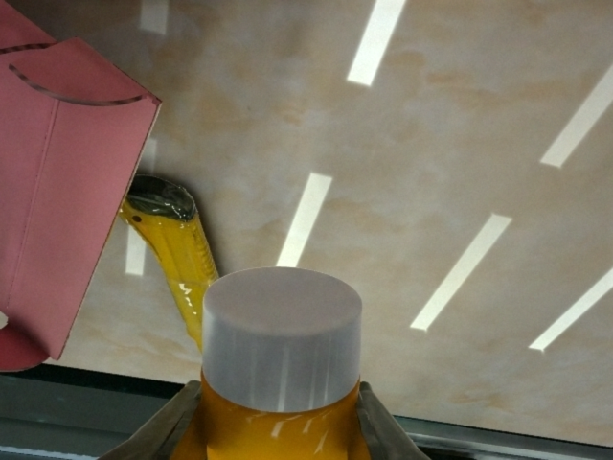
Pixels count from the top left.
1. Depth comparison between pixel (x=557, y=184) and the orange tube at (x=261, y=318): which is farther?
pixel (x=557, y=184)
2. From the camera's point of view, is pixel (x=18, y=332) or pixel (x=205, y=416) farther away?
pixel (x=18, y=332)
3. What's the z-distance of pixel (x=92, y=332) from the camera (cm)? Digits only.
31.4
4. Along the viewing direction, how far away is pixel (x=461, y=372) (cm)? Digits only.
33.9
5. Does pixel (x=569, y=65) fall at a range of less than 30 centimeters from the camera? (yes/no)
yes
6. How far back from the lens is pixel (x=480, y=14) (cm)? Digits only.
17.8
